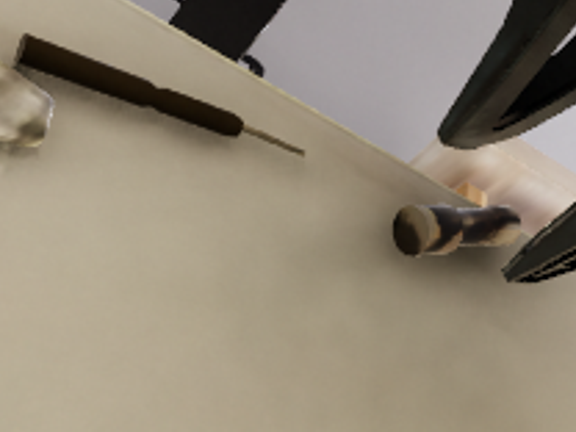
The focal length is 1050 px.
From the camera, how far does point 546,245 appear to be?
223mm

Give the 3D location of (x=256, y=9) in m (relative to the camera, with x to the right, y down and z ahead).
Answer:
(-0.016, -0.110, 0.576)

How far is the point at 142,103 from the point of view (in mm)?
227

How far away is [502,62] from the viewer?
9.02 inches

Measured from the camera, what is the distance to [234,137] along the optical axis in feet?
0.778

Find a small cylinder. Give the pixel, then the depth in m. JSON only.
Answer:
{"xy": [438, 222], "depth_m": 0.243}

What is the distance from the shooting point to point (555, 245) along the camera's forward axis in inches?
8.70

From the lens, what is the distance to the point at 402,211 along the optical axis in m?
0.246

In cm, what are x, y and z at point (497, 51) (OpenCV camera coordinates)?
(4.6, -3.6, 23.0)

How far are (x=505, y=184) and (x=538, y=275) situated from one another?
0.282 m

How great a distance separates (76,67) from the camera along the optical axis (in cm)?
21.9

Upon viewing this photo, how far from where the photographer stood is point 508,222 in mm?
260

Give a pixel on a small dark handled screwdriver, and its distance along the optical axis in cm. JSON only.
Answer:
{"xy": [62, 65], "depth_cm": 21.8}
